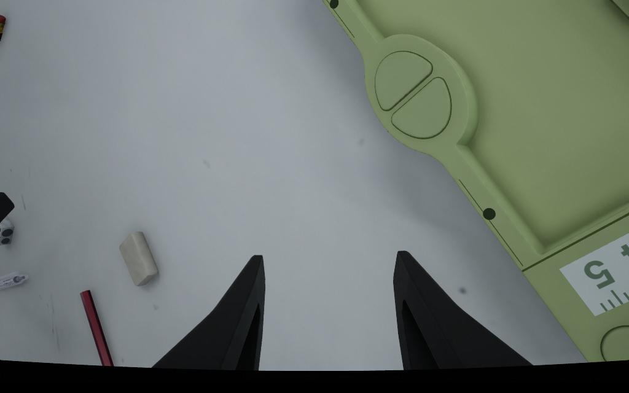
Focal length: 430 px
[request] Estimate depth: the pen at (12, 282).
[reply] I'd estimate 0.459 m.
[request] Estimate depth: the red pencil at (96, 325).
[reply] I'd estimate 0.385 m.
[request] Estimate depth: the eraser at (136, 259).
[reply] I'd estimate 0.333 m.
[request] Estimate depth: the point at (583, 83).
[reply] I'd estimate 0.153 m.
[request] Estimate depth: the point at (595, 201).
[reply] I'd estimate 0.154 m.
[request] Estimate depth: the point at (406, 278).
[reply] I'd estimate 0.119 m.
